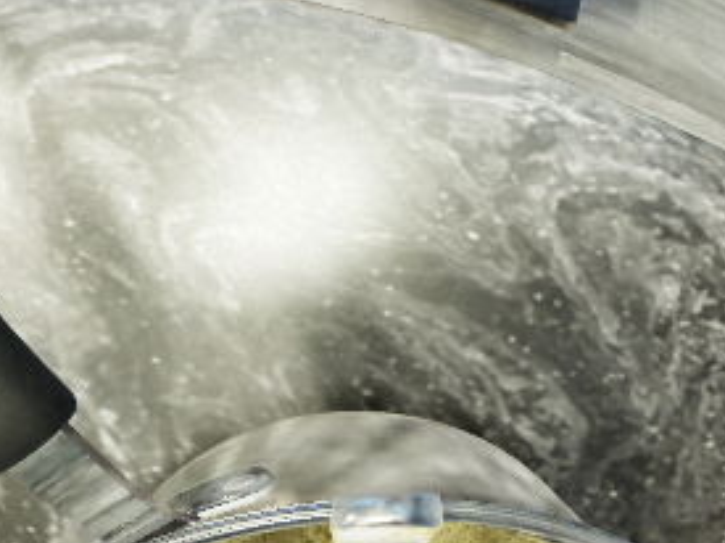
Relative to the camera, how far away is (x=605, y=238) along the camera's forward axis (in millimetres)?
191

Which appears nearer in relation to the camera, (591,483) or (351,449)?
(351,449)

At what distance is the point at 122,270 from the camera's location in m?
0.181

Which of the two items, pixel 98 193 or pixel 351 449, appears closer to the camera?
pixel 351 449

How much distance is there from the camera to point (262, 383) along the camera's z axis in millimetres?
186

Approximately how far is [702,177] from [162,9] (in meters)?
0.177

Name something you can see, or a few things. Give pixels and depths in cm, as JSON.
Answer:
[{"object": "fork", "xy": [362, 533], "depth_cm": 8.8}]

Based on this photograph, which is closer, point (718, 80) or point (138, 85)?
point (138, 85)

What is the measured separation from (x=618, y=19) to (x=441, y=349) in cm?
110.2

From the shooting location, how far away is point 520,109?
18.7cm

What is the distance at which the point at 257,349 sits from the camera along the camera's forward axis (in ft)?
0.607

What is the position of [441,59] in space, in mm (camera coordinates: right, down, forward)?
(24, -63, 184)

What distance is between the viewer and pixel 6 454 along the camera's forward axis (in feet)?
0.266

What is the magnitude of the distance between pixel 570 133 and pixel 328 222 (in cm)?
7.9

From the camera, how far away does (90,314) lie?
18.1cm

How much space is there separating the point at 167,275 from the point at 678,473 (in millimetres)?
181

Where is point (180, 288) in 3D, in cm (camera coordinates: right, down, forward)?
(-5.3, 0.4, 18.3)

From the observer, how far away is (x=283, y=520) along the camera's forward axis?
0.087 metres
